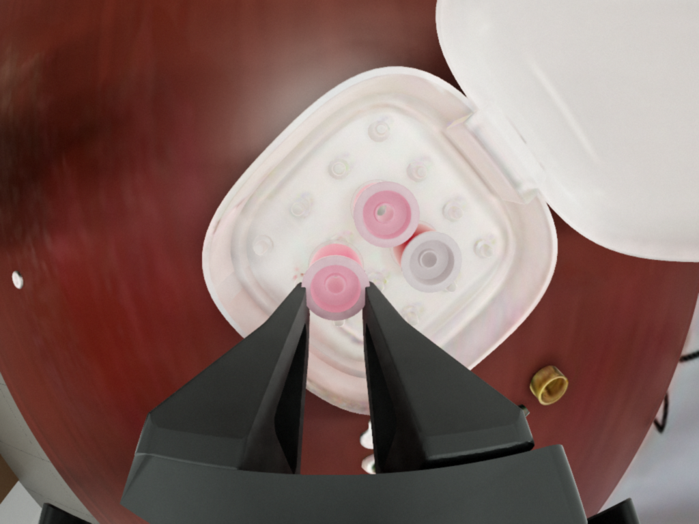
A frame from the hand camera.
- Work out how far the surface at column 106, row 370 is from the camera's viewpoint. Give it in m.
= 0.159
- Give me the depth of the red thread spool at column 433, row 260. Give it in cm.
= 12.3
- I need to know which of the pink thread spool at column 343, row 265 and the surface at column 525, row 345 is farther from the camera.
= surface at column 525, row 345
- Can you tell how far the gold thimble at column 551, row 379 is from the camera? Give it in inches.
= 6.1
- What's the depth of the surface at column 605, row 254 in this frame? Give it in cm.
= 14.9
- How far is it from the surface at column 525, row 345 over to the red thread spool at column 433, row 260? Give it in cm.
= 8.9
